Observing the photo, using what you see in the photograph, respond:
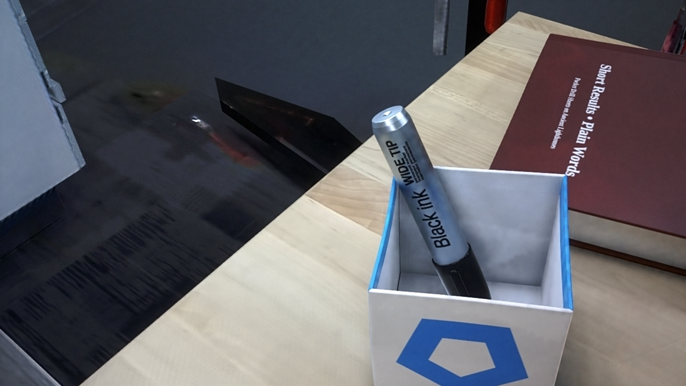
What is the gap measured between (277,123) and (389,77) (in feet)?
1.732

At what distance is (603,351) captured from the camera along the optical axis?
38.4 cm

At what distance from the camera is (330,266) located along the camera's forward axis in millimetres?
443

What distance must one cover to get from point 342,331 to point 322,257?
0.060 metres

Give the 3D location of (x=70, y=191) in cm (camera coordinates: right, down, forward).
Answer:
(-74.1, -0.5, 184.5)

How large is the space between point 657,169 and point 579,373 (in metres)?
0.148

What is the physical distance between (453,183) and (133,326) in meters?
1.280

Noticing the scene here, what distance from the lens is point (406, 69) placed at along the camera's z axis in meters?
2.180

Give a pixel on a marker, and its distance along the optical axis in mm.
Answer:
(414, 186), 351 mm

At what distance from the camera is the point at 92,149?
77.74 inches

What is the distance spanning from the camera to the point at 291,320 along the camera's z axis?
0.413 meters

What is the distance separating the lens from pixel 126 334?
58.50 inches

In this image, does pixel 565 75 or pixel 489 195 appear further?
pixel 565 75

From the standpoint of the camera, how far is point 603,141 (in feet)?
1.504

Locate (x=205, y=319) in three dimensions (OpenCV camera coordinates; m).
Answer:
(-0.085, 0.078, 0.417)

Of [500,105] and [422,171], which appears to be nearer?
[422,171]

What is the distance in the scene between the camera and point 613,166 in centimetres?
44.0

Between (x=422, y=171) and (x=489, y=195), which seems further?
(x=489, y=195)
